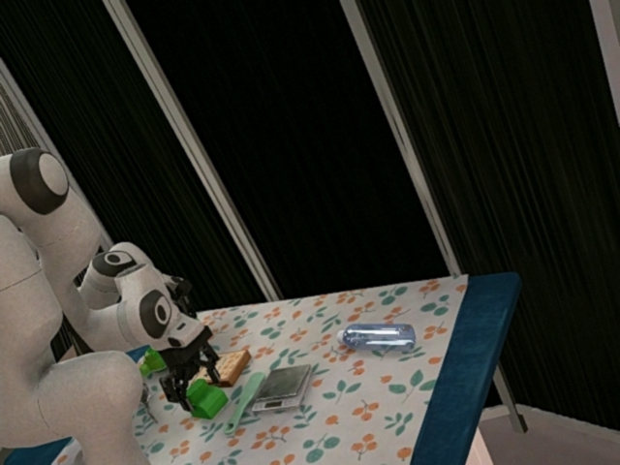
Prompt: How far is it from the blue plastic water bottle at [396, 339] over to the surface at [434, 444]? Measure in m. A rough figure will do.
Response: 0.3 metres

Prompt: How far is it from the light green brush at [257, 377] over to the surface at [0, 454]? Measure in m. A rough figure will do.
Response: 1.4 metres

Prompt: How far is it from the green toy block at [204, 401] over to the surface at [70, 287]? Measure in m. A rough figure will do.
Response: 0.4 metres

Prompt: How far is it from the surface at [256, 430] over to the digital scale at [286, 387]? Measure in m. A rough figure will do.
Response: 0.1 metres

Prompt: How far is it from the surface at [173, 322] over to the surface at [228, 349]? Measure in m. A rough figure will do.
Response: 0.3 metres

